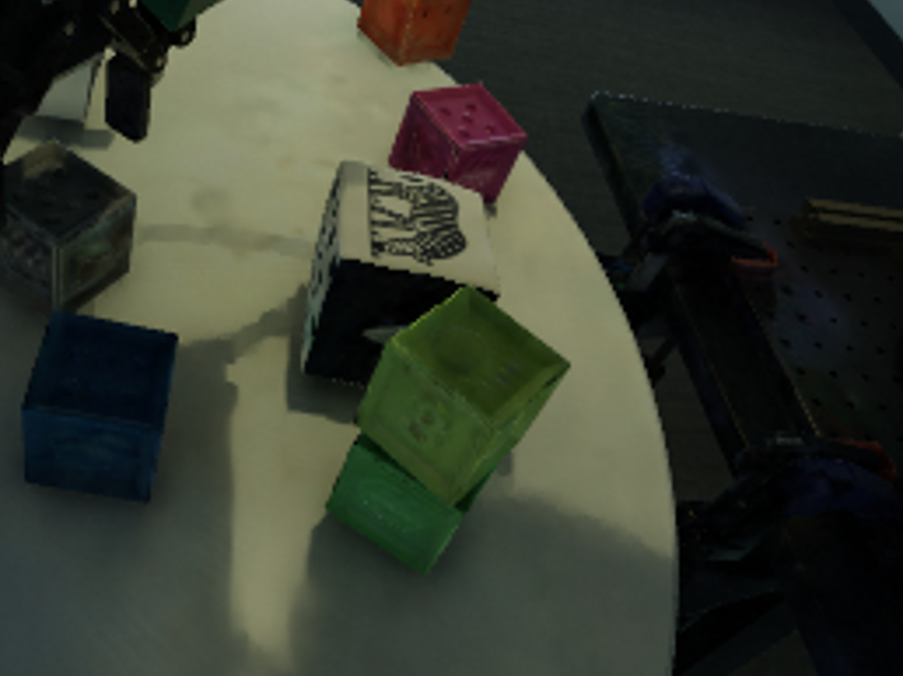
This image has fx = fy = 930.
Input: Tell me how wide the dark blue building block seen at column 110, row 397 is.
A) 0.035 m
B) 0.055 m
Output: B
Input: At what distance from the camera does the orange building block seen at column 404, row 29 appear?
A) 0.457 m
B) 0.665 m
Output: B
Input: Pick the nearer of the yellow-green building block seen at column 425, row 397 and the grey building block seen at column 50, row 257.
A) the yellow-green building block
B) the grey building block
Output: A
